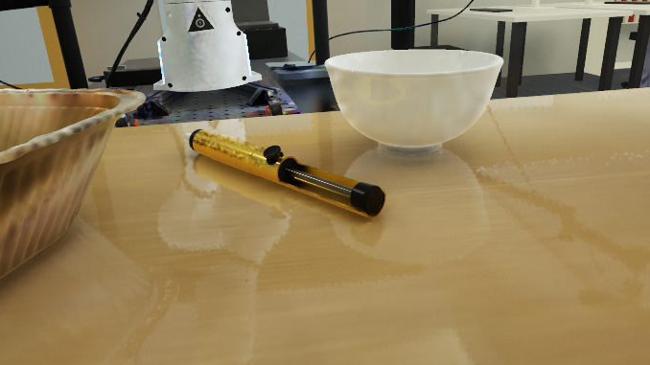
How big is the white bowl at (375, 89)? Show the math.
True size ≈ 10.2 cm
Edge pixels: (336, 102), (488, 102)
Size in pixels = 488 - 336 = 152 px
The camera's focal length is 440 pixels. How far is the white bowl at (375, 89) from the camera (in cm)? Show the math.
Distance from the camera = focal length × true size / size in pixels = 440 × 10.2 / 152 = 29.5 cm
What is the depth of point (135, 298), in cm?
17.9
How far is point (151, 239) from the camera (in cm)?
22.3
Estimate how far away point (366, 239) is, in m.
0.214
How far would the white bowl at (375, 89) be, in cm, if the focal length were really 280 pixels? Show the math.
Distance from the camera = focal length × true size / size in pixels = 280 × 10.2 / 152 = 18.8 cm
